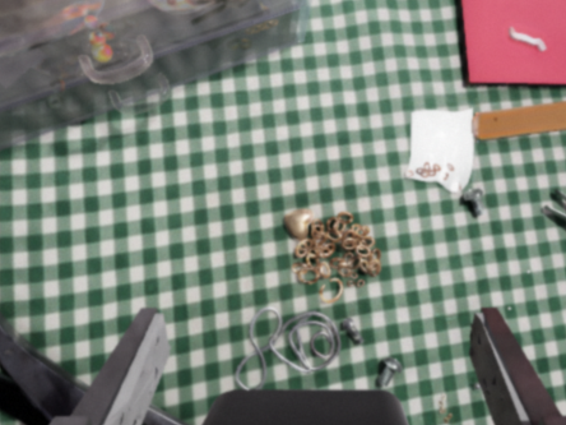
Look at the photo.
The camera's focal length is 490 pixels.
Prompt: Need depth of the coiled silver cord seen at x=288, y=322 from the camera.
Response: 278 mm

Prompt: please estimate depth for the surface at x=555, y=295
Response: 290 mm

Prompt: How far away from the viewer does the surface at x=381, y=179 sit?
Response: 292 mm

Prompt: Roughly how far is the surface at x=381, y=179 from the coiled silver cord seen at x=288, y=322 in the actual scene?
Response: 99 mm

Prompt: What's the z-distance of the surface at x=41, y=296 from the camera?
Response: 277 mm

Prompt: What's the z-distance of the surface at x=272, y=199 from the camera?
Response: 288 mm

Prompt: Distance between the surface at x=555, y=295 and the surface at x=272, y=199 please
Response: 180 mm

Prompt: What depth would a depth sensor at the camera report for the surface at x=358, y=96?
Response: 297 mm

